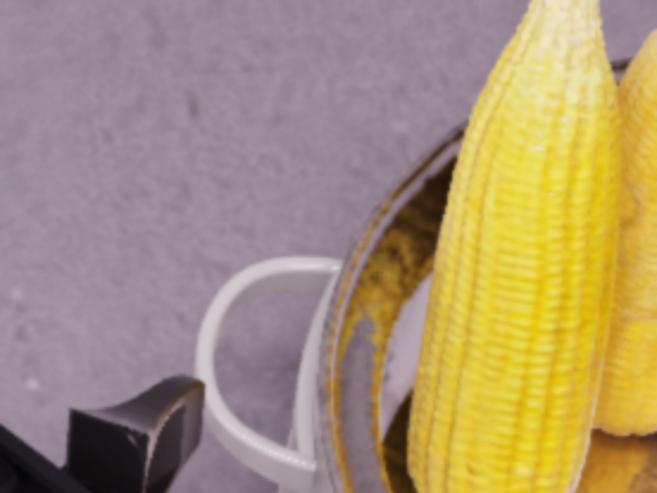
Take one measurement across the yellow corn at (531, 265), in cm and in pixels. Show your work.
True size ≈ 5.2 cm
Endpoints: (435, 250), (613, 279)
Size in pixels = √((613 - 435)² + (279 - 250)²) = 180 px
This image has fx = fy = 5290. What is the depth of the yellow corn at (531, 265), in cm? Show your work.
Depth = focal length × true size / size in pixels = 5290 × 5.2 / 180 = 152.8 cm
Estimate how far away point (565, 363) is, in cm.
153.7
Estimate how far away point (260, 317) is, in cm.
168.7
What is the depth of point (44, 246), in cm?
169.7
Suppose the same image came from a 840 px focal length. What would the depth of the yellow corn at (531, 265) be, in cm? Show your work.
Depth = focal length × true size / size in pixels = 840 × 5.2 / 180 = 24.3 cm
